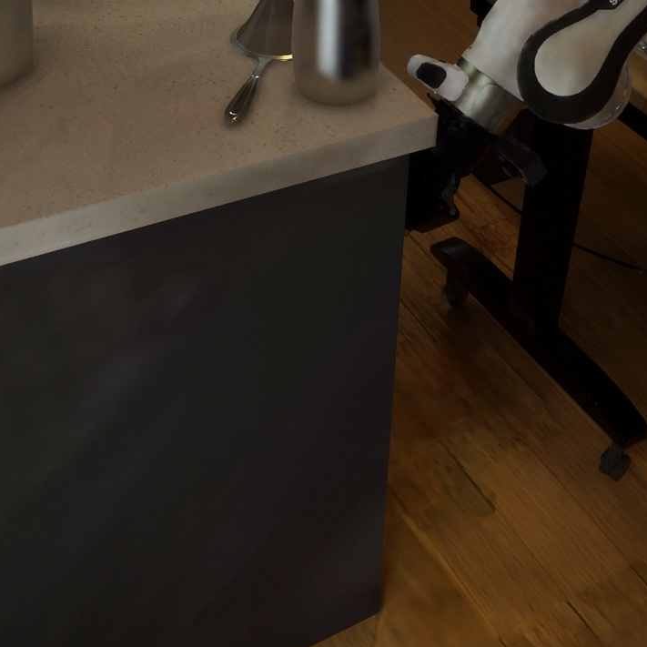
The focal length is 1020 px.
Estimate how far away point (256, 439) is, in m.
1.194
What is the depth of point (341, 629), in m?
1.601
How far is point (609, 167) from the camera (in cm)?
261.7
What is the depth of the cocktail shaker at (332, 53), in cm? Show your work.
True span ~ 8.3 cm
Endpoints: (292, 53), (379, 53)
Span in the image = 379 - 292 = 87 px
Depth = focal length * true span / span in the image = 1020 * 8.3 / 87 = 97.3 cm
